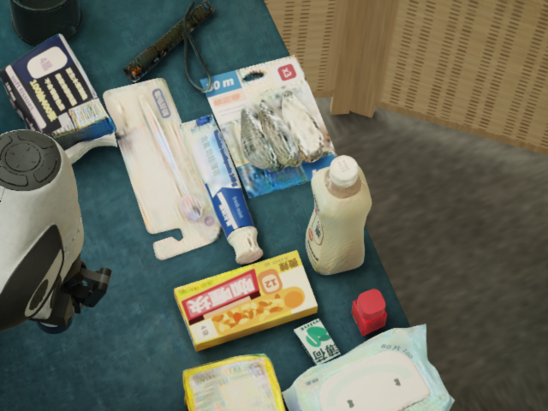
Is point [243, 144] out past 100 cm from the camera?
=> yes
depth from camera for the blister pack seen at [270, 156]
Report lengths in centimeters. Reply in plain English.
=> The camera is separated from the blister pack seen at [270, 156] by 218 cm.
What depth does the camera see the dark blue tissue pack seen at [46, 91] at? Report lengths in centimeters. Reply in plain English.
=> The depth at the dark blue tissue pack seen at [46, 91] is 219 cm.
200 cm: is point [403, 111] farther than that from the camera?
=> yes
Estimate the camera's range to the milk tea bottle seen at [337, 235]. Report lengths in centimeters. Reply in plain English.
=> The camera is separated from the milk tea bottle seen at [337, 235] by 206 cm.
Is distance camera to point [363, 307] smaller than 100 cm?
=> no
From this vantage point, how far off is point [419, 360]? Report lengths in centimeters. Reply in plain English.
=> Relative to the camera, point [419, 360] sits at a depth of 204 cm.
